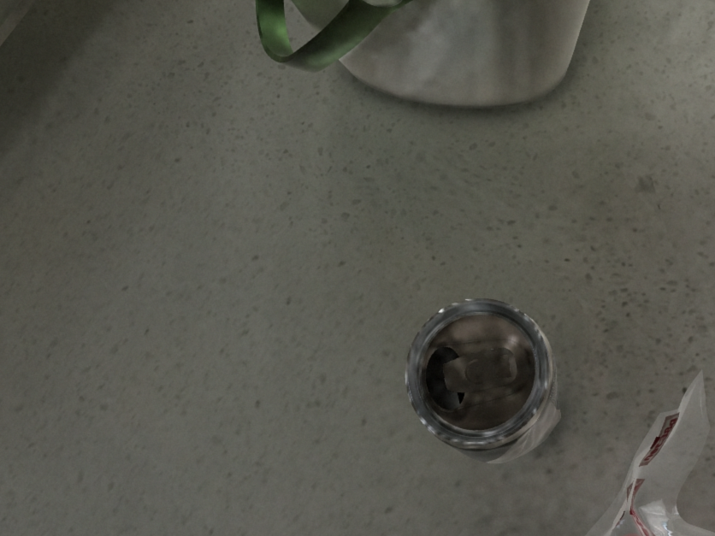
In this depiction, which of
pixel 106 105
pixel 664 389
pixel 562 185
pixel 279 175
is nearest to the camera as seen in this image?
pixel 664 389

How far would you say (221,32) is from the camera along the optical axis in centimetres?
56.0

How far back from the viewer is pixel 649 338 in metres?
0.461

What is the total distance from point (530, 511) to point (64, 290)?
30.5 centimetres

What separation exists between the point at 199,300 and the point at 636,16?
0.301 metres

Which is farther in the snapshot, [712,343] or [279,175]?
[279,175]

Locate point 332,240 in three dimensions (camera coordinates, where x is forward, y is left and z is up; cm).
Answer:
(51.2, 1.5, 1.6)

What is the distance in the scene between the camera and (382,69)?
470 millimetres

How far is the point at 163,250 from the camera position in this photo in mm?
534

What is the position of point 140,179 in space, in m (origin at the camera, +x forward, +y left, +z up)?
(0.548, 0.134, 0.055)

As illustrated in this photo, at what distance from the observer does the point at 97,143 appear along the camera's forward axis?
0.561m

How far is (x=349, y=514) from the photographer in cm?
47.4

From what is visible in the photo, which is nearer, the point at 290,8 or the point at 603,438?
the point at 603,438

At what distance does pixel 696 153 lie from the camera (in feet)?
1.569

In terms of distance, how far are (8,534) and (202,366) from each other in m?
0.149

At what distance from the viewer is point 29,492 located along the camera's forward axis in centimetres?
51.7

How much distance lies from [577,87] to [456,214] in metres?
0.100
